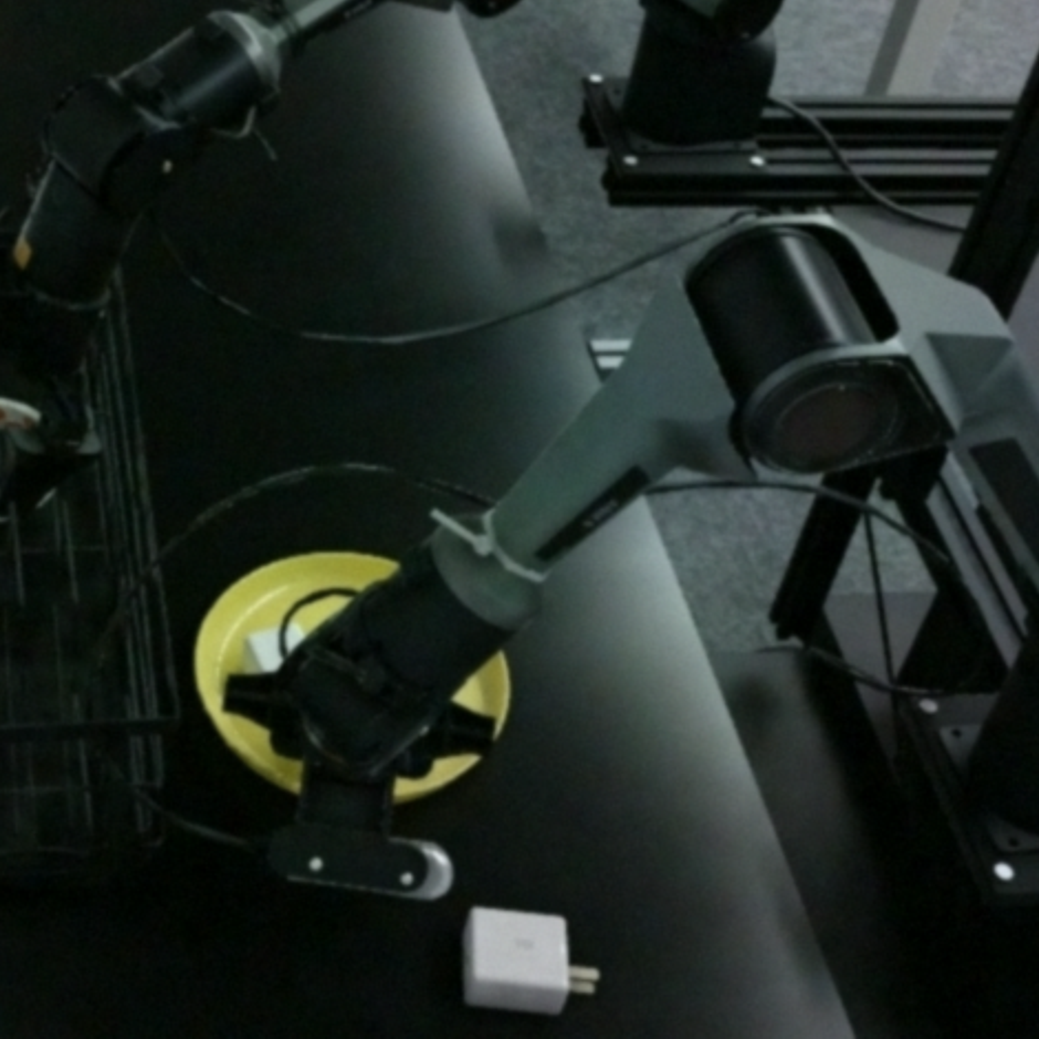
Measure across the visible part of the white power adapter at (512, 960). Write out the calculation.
Actual size ≈ 6.9 cm
Edges: (464, 955), (596, 969)
Size in the image = √((596 − 464)² + (969 − 955)²) = 133 px
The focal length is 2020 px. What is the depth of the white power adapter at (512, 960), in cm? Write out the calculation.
Depth = focal length × actual size ÷ size in the image = 2020 × 6.9 ÷ 133 = 104.8 cm
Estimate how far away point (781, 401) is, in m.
0.762
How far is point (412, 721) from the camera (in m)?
0.888
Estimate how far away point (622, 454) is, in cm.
81.1
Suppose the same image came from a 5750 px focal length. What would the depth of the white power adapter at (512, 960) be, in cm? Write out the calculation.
Depth = focal length × actual size ÷ size in the image = 5750 × 6.9 ÷ 133 = 298.3 cm
